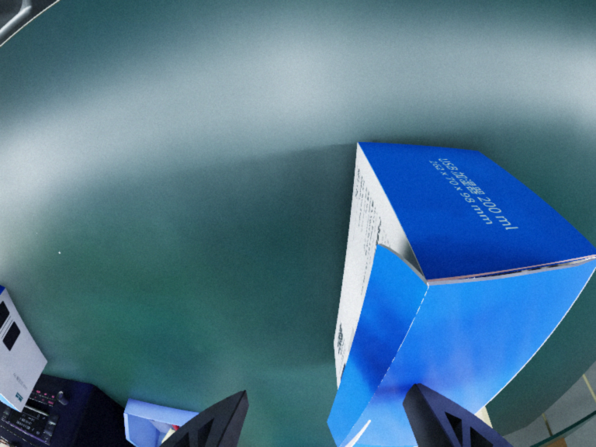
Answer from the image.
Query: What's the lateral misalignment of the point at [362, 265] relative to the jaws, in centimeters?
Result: right by 2.0
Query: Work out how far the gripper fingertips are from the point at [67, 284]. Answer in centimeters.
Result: 25.0
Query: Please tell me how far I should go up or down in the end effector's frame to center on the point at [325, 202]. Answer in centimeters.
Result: up by 4.2
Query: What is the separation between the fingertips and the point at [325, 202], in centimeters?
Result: 10.5
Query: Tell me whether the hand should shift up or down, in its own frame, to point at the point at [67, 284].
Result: down
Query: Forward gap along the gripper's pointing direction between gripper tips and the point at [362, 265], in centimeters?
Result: 6.0
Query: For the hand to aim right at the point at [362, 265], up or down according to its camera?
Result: up
